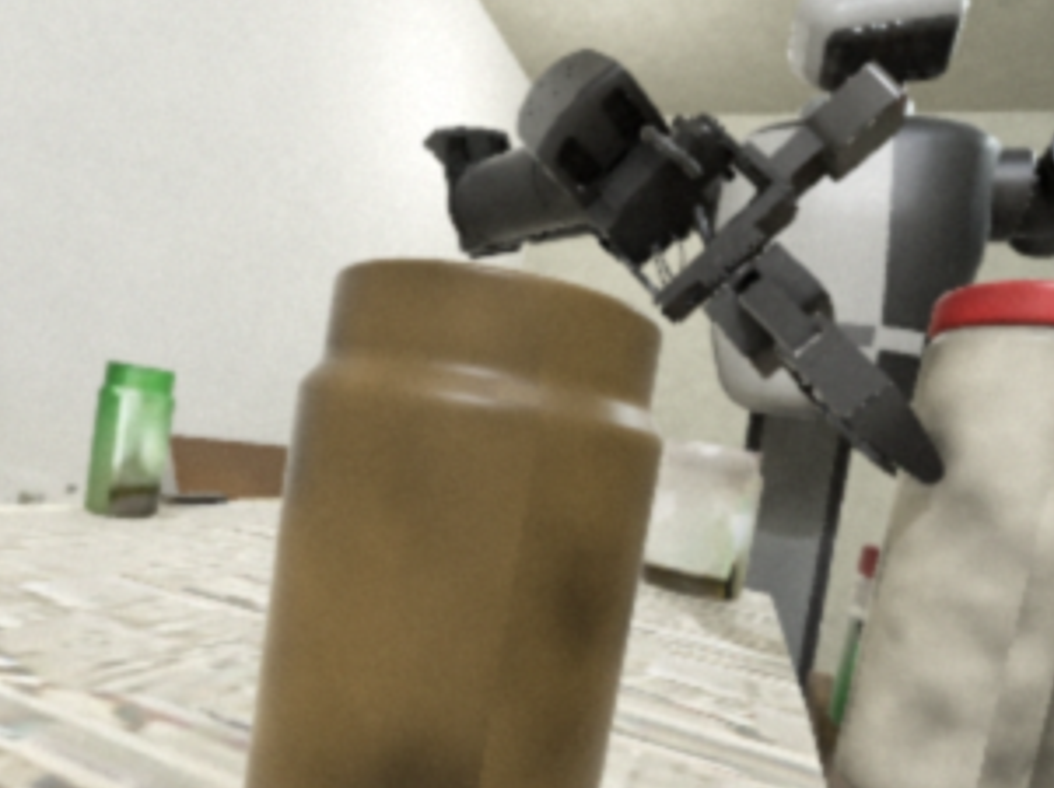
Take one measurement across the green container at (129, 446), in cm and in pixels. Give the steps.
Actual span ≈ 13.2 cm
Endpoints: (119, 517), (141, 364)
Apparent span = √((141 − 119)² + (517 − 364)²) = 155 px
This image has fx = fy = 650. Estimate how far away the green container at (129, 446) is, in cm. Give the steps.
Distance = focal length × actual span / apparent span = 650 × 13.2 / 155 = 55.4 cm
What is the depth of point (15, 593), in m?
0.34
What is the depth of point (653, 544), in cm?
65.5
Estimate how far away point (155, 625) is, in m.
0.32
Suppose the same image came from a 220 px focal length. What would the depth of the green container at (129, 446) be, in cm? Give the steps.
Distance = focal length × actual span / apparent span = 220 × 13.2 / 155 = 18.7 cm
